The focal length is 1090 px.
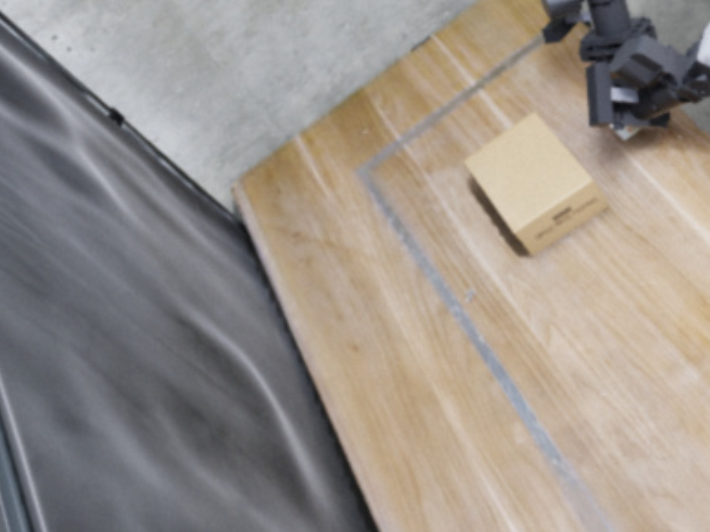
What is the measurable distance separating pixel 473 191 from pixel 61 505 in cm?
121.5

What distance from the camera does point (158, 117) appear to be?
2112 mm

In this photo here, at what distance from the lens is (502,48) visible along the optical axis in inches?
81.10

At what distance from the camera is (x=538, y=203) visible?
5.535 ft

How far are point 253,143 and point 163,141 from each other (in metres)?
0.186

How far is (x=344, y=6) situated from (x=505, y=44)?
1.044 feet

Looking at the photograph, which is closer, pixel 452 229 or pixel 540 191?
pixel 540 191

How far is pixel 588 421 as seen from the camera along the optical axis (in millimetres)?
1513

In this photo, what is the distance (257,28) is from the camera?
81.31 inches

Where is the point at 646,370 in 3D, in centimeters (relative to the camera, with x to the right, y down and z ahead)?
(39.7, 14.1, 151.3)

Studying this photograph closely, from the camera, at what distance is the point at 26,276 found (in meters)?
1.056

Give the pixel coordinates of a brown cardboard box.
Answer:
(535, 192)

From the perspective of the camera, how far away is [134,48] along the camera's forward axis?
6.590 ft

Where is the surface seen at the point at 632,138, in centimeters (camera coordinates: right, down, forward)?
(44.4, -20.6, 176.7)

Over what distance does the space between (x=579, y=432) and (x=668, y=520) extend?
0.178m

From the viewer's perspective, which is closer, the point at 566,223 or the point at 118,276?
the point at 118,276

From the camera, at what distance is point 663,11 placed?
7.717ft

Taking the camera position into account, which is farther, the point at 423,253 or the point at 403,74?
the point at 403,74
